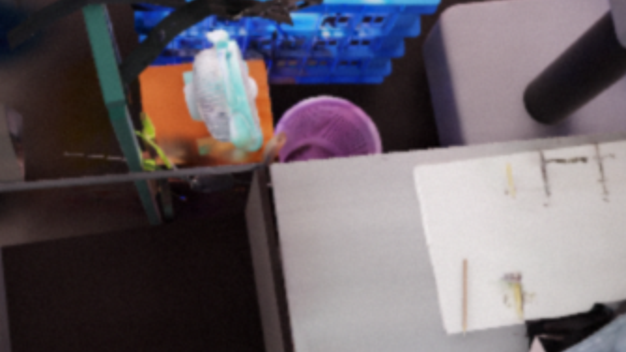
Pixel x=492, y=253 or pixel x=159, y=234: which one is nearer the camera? pixel x=492, y=253
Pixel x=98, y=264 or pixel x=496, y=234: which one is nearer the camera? pixel x=496, y=234
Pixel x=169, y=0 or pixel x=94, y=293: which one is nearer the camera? pixel x=169, y=0
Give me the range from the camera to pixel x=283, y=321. ~153 cm
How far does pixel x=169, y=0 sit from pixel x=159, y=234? ~77 cm
